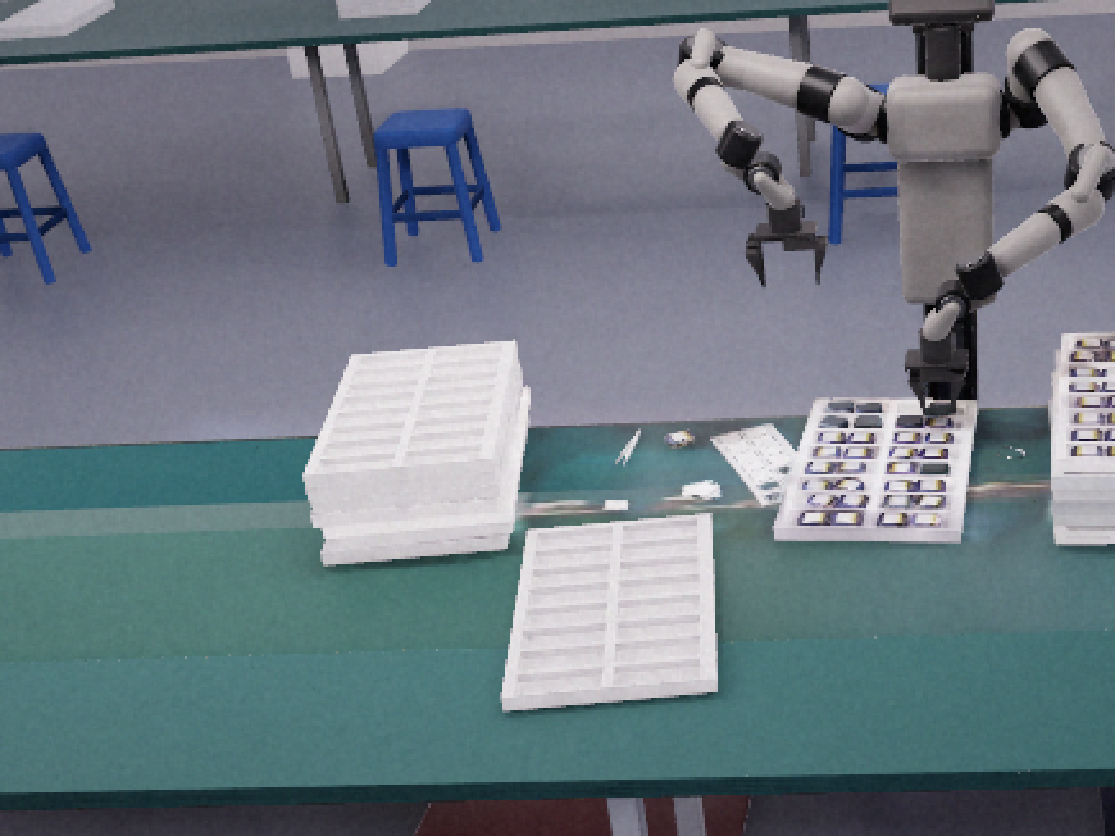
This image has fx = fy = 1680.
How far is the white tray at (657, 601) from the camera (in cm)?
237.0
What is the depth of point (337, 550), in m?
2.570
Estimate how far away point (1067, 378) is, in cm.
264.8
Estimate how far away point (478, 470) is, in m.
2.515
